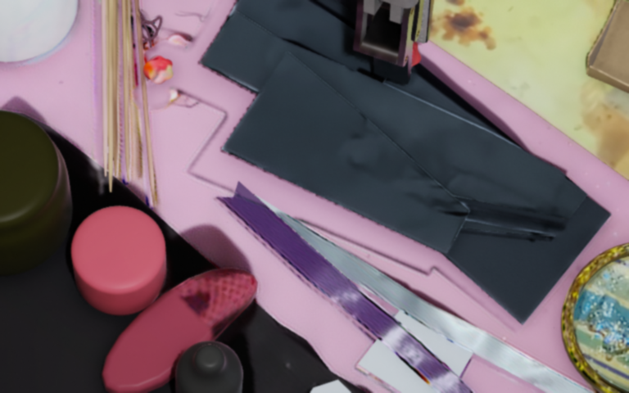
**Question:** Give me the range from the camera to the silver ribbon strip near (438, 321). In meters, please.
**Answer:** 1.25

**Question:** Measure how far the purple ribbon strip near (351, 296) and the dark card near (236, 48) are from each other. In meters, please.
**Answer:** 0.18

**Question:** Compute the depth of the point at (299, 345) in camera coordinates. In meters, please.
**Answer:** 1.24

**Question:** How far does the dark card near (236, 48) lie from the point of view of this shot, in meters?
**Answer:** 1.29

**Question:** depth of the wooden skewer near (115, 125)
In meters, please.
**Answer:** 1.29

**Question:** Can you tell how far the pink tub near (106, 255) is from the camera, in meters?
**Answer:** 1.20

